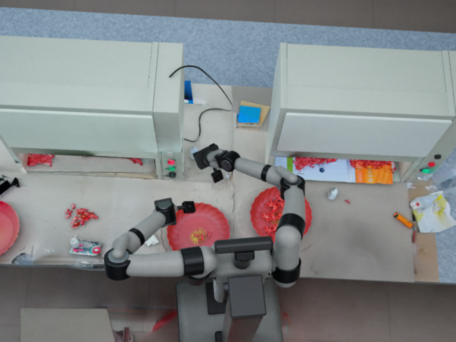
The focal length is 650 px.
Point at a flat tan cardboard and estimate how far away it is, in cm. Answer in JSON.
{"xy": [266, 110], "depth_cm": 287.0}
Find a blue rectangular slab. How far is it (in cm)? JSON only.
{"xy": [247, 112], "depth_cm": 285.4}
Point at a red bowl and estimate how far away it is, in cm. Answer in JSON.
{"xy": [258, 220], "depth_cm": 266.7}
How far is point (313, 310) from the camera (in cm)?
324.6
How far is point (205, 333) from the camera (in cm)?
298.4
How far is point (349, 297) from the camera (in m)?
3.278
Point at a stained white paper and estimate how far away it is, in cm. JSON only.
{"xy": [431, 213], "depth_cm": 271.6}
